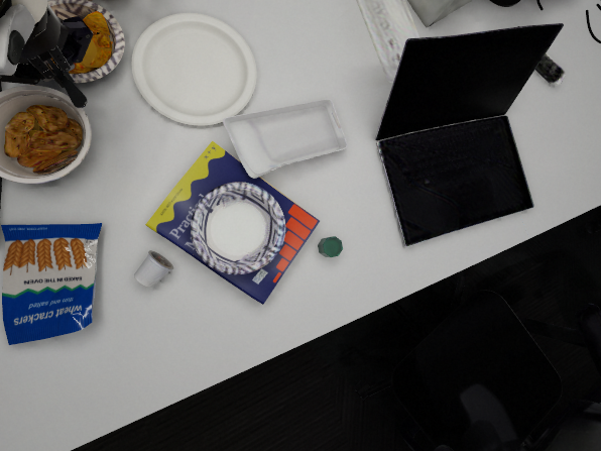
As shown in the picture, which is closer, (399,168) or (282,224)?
(282,224)

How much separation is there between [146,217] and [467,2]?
2.857 feet

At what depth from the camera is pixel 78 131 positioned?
24.46 inches

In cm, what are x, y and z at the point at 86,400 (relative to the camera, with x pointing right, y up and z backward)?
(-34.1, -27.7, -62.8)

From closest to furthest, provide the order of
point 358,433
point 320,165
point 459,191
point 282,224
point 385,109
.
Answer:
point 282,224 → point 385,109 → point 320,165 → point 459,191 → point 358,433

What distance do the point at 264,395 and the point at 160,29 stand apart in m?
1.24

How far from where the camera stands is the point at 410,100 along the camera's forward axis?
0.68m

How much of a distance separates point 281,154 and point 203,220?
0.19 m

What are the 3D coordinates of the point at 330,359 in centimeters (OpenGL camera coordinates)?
(12.2, -52.2, -146.2)

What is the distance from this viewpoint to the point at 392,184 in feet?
2.45

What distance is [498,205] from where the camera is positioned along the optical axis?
31.35 inches

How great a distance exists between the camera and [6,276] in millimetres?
596

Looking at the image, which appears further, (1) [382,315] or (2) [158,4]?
(1) [382,315]

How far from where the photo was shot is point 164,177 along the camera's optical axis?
672 mm

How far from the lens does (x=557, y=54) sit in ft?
2.89

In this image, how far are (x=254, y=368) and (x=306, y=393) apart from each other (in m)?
0.22

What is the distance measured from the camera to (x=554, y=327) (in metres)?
1.11
